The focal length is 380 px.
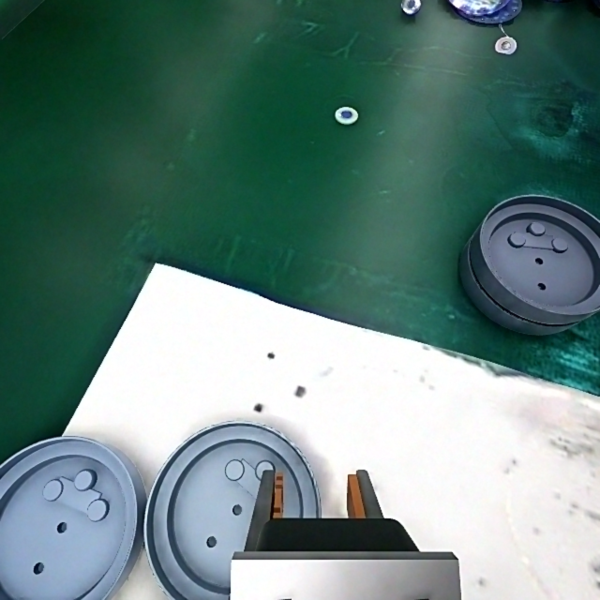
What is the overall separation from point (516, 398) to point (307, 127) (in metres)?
0.193

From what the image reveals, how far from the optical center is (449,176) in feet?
0.734

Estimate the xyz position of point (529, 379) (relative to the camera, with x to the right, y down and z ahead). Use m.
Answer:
(0.104, 0.036, 0.171)

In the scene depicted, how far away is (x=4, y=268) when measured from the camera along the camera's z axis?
0.197 meters

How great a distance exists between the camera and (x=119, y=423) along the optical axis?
163 millimetres

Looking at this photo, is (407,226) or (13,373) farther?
(407,226)

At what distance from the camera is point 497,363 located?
176 mm

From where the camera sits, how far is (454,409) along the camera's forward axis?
0.166 metres

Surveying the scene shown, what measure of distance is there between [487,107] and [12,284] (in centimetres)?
30.2

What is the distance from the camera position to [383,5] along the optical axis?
29.9 cm

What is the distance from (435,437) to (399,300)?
66mm

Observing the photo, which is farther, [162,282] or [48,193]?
[48,193]

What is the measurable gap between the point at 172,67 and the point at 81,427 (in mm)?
243

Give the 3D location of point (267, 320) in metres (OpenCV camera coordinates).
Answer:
(-0.016, 0.010, 0.183)

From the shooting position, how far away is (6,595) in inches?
5.25

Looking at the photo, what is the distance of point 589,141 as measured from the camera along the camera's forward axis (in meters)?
0.236

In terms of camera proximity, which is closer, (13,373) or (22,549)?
(22,549)

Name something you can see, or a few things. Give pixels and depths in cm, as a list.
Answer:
- dark grey disc (523,241): 18.1 cm
